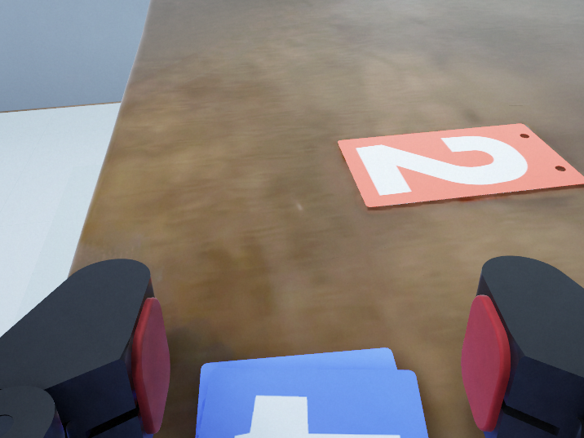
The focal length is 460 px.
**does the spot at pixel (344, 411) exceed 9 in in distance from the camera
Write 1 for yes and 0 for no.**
0

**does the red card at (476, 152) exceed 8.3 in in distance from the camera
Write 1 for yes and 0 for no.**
1

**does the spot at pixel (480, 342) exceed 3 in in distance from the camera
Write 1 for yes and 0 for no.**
1

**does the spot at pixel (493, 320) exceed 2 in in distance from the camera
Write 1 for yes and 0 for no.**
1

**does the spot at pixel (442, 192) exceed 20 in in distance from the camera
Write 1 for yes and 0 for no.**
0

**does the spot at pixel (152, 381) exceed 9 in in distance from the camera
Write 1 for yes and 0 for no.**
0

